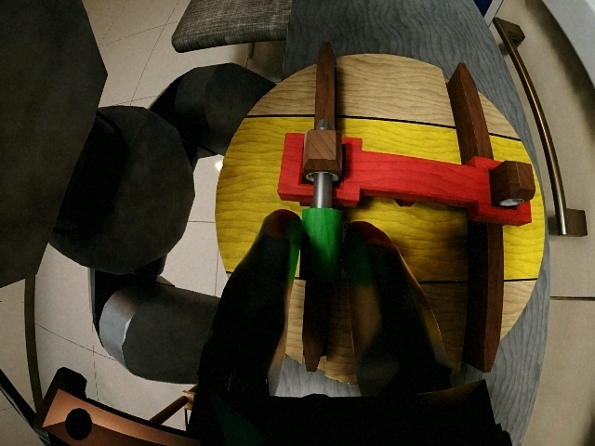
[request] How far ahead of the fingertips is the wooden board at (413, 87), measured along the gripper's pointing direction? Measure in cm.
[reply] 8.5 cm
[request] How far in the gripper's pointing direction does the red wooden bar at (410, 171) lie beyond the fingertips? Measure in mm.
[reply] 16 mm
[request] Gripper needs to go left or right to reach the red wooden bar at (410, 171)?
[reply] right
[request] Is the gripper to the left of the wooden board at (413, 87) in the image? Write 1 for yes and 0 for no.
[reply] 1
